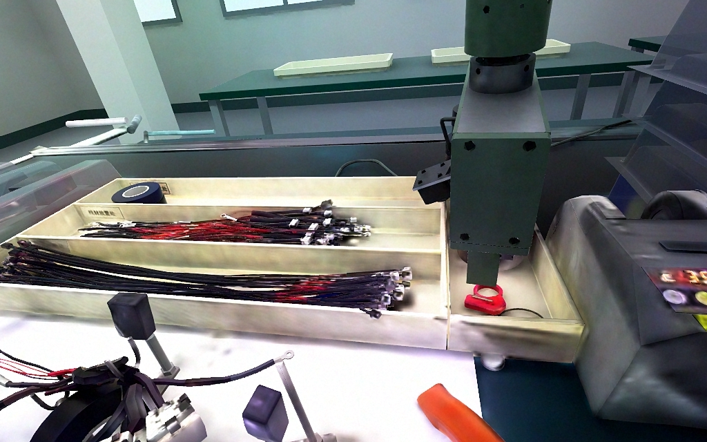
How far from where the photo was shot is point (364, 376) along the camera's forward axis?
0.312 meters

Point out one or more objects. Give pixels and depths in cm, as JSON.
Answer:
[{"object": "bent orange bar", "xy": [474, 430], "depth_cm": 23.8}]

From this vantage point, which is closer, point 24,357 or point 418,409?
point 418,409

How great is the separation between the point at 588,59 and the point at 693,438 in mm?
1663

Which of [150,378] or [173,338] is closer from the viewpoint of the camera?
[150,378]

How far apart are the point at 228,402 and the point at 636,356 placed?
30.3 centimetres

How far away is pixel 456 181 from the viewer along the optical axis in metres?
0.181

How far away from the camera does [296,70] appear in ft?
5.908

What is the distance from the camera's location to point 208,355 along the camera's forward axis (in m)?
0.349

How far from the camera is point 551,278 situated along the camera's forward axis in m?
0.350

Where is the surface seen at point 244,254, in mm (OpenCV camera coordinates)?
(-139, 42, 450)

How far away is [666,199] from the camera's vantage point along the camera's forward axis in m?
0.319

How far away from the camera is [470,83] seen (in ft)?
0.713

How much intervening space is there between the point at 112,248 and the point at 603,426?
0.578 meters

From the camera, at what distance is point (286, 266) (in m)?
0.447

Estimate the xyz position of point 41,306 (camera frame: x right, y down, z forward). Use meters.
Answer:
(-0.369, 0.101, 0.420)

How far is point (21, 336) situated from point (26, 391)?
0.744 ft

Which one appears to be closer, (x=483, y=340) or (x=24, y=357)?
(x=483, y=340)
